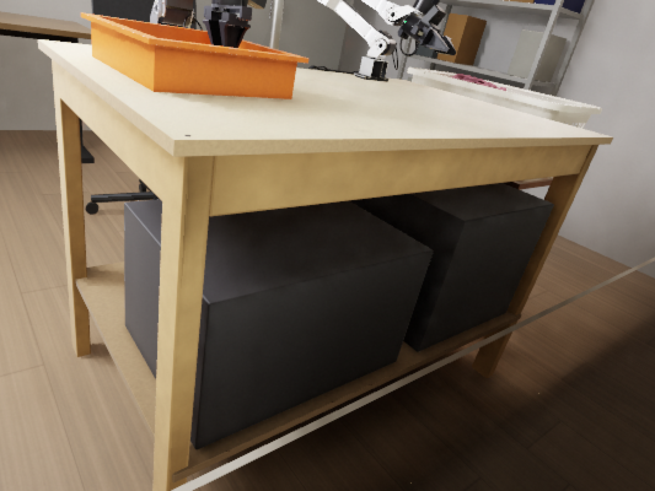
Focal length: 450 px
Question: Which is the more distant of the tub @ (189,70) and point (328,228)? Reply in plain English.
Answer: That's point (328,228).

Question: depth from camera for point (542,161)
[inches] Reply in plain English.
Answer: 43.2 inches, roughly.

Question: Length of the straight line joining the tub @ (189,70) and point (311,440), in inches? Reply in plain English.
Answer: It's about 37.7 inches.

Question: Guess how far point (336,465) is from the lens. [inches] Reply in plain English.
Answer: That's 45.4 inches.

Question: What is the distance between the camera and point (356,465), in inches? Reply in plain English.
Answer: 46.0 inches or so.

